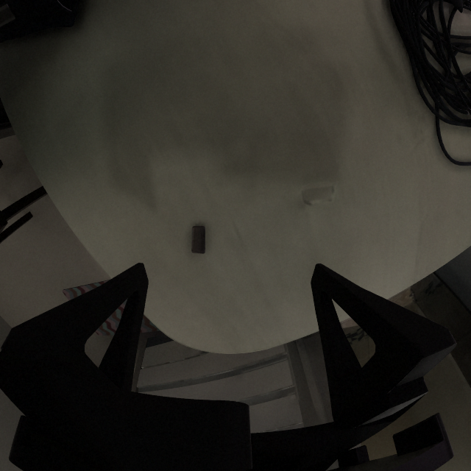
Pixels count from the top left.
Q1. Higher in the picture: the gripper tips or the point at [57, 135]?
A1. In the picture, the point at [57, 135] appears higher than the gripper tips.

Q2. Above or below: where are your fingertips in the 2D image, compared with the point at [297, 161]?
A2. The fingertips appear below the point at [297, 161] in the 2D image.

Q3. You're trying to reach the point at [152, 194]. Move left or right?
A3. I'm going with left.

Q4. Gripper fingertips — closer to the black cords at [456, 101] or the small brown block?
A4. The small brown block is nearest.

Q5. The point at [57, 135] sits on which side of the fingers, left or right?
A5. Left.

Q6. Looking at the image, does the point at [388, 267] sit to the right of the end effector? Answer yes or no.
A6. Yes.

